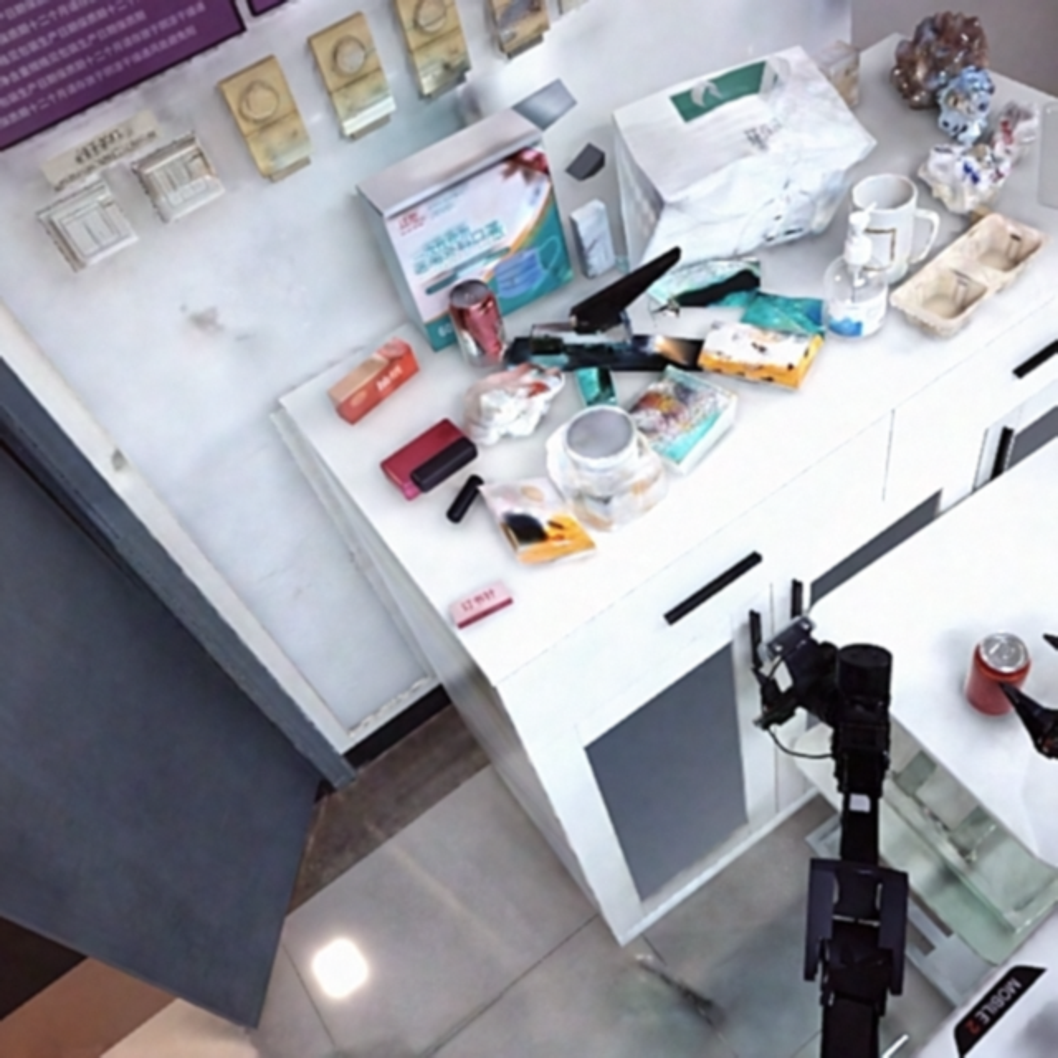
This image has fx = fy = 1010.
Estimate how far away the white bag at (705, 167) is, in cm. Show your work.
True span ~ 32.2 cm
Opposite edges: (621, 192), (860, 124)
Span in pixels = sqrt((860 - 621)**2 + (192 - 124)**2) = 248 px
Depth = focal length * true span / span in pixels = 1010 * 32.2 / 248 = 131.1 cm
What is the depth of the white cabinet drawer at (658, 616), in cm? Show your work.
True span ~ 59.7 cm
Opposite edges: (511, 721), (887, 453)
Span in pixels = sqrt((887 - 511)**2 + (721 - 453)**2) = 462 px
Depth = focal length * true span / span in pixels = 1010 * 59.7 / 462 = 130.5 cm
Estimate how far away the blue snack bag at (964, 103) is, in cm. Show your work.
True span ~ 7.8 cm
Opposite edges: (937, 97), (988, 109)
Span in pixels = sqrt((988 - 937)**2 + (109 - 97)**2) = 52 px
Depth = focal length * true span / span in pixels = 1010 * 7.8 / 52 = 151.5 cm
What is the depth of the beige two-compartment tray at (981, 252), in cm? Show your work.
True span ~ 20.1 cm
Opposite edges: (910, 323), (1027, 226)
Span in pixels = sqrt((1027 - 910)**2 + (323 - 226)**2) = 152 px
Depth = focal length * true span / span in pixels = 1010 * 20.1 / 152 = 133.6 cm
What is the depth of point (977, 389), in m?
1.354
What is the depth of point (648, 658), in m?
1.302
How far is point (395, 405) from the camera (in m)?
1.413
